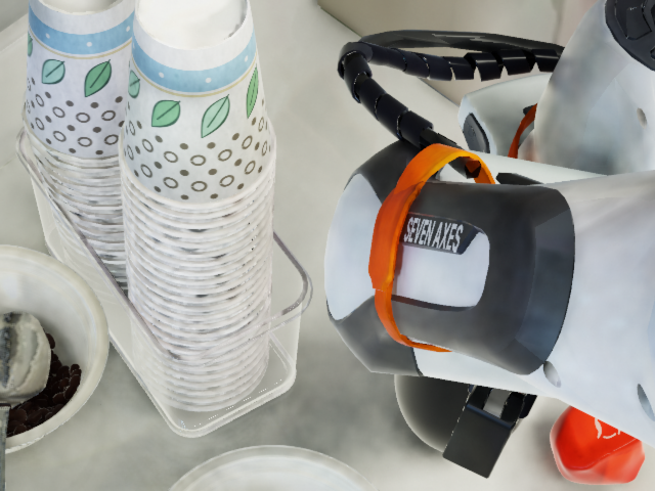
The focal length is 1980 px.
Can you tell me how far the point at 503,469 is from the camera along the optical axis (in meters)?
1.247

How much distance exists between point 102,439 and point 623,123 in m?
0.539

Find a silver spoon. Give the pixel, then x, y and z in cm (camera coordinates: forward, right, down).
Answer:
(8, 386), at (124.7, -20.1, 8.9)

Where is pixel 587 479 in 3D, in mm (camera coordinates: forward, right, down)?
(1223, 161, 144)

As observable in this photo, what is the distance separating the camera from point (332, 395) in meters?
1.275

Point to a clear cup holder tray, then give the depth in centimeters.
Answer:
(188, 389), 119.8 centimeters

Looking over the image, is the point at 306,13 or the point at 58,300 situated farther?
the point at 306,13

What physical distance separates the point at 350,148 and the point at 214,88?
38.8cm

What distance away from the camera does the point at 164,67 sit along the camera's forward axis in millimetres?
1007

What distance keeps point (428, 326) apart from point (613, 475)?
1.818 ft

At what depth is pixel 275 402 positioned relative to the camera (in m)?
1.270

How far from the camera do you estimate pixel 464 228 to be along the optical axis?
67.1 cm

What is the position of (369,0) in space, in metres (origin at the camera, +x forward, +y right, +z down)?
(1.421, 0.030, -0.176)

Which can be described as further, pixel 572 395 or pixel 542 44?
pixel 542 44

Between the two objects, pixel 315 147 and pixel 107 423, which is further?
pixel 315 147

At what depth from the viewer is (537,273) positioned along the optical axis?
0.617 m

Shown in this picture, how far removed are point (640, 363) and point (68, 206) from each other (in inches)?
27.25

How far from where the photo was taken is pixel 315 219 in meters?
1.359

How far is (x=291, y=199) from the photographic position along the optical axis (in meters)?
1.368
